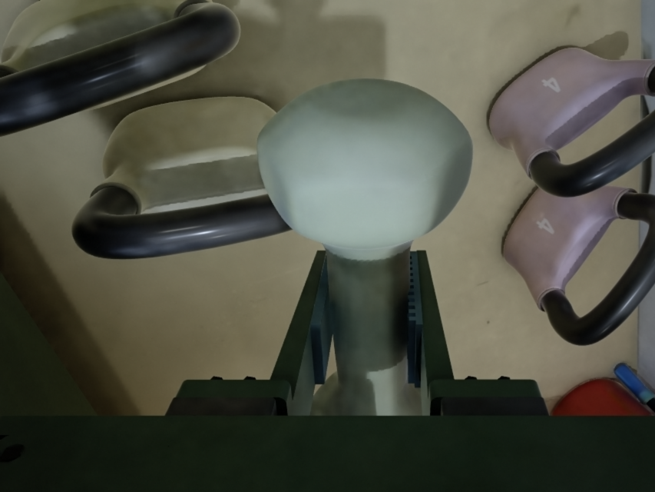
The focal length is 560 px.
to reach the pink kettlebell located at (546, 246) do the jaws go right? yes
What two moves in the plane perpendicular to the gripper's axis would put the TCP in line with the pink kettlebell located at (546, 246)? Move 0.166 m right and 0.158 m down.
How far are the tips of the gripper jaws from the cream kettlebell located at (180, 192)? About 0.234 m straight-line.
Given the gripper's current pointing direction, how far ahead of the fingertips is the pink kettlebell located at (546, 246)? The pink kettlebell located at (546, 246): 0.334 m.
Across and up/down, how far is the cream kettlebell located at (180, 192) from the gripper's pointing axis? Go 0.140 m left and 0.038 m down.
